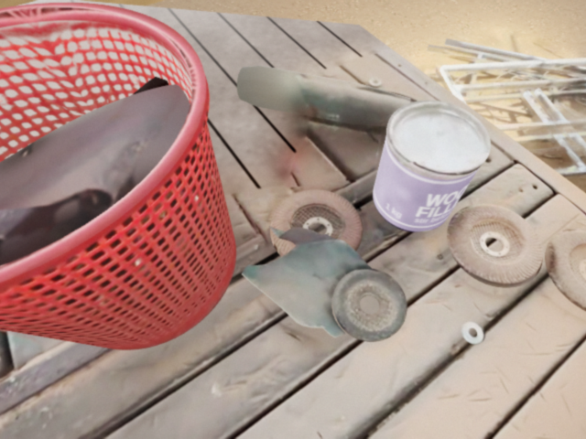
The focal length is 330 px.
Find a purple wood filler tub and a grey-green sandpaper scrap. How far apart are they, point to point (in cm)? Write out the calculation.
Purple wood filler tub: pixel (409, 201), depth: about 38.4 cm
Grey-green sandpaper scrap: pixel (312, 294), depth: about 38.2 cm
Gap across the image: about 15.4 cm
Depth gap = 38.4 - 38.2 = 0.2 cm
Straight-line distance = sqrt(gap across the image^2 + depth gap^2) = sqrt(15.4^2 + 0.2^2) = 15.4 cm
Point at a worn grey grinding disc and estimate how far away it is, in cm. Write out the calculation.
Location: (396, 299)
Edge pixels: (352, 270), (386, 338)
Span in the image = sqrt((386 - 352)^2 + (338 - 270)^2) = 76 px
Real span: about 8.3 cm
Depth = focal length * real span / span in the image = 330 * 8.3 / 76 = 36.0 cm
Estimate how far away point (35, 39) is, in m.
0.279
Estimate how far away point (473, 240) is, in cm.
42.1
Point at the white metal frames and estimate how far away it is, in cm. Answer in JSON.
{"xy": [462, 87], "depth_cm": 156.1}
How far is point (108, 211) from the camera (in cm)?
16.9
